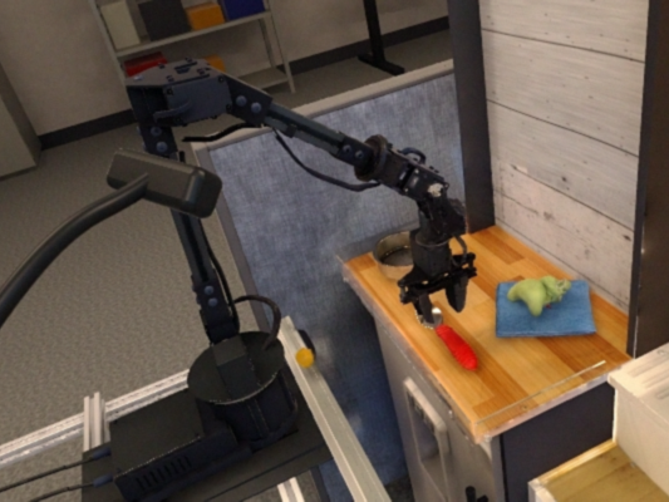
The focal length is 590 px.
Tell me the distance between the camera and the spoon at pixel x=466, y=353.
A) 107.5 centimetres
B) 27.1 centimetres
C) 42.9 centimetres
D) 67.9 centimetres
D
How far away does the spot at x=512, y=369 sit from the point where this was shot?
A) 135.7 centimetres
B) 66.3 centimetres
B
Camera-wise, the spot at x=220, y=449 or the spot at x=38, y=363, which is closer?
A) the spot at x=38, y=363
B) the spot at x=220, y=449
B
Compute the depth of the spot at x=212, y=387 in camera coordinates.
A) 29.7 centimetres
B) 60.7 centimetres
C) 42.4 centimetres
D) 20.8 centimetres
B
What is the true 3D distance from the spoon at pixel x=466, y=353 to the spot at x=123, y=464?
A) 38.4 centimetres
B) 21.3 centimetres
A
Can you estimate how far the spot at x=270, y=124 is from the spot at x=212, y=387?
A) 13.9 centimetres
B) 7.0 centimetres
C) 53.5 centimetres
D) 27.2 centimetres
D
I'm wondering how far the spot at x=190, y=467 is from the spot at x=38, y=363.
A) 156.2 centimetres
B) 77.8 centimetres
A
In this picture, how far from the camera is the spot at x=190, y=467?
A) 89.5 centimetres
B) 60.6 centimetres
B
